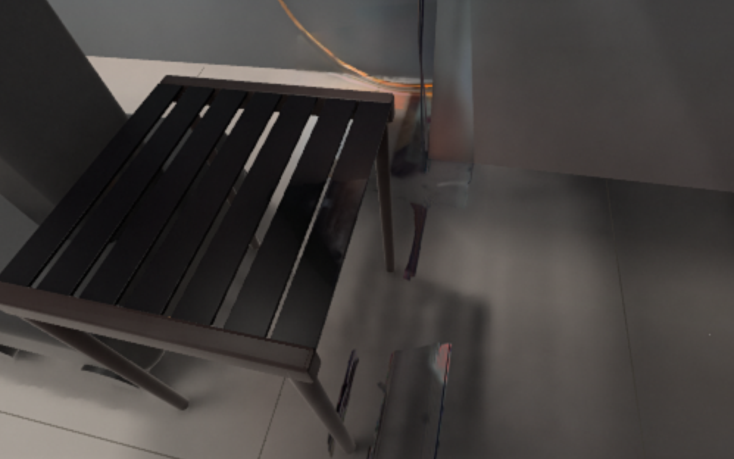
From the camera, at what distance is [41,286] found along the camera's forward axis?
0.387 metres

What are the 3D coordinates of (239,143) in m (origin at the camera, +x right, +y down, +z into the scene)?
(-0.150, -0.100, 0.481)

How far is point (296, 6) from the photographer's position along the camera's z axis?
114.6cm

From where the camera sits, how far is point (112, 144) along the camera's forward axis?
19.56 inches

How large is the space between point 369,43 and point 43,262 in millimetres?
1020

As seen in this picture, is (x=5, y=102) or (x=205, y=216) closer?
(x=205, y=216)

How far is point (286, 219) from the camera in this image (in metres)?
0.410

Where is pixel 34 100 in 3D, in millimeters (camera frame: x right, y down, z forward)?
(-400, -155, 496)

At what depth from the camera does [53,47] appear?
0.509m

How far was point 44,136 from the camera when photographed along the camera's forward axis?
1.688 ft

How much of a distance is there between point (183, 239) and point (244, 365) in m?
0.143

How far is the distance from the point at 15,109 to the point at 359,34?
0.896 meters

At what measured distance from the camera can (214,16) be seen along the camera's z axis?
1229 millimetres

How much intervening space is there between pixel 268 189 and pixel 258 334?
0.526 feet

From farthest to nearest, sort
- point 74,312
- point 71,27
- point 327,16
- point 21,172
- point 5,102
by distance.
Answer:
point 71,27
point 327,16
point 21,172
point 5,102
point 74,312

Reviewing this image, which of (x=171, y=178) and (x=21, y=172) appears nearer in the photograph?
(x=171, y=178)

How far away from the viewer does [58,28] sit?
511mm
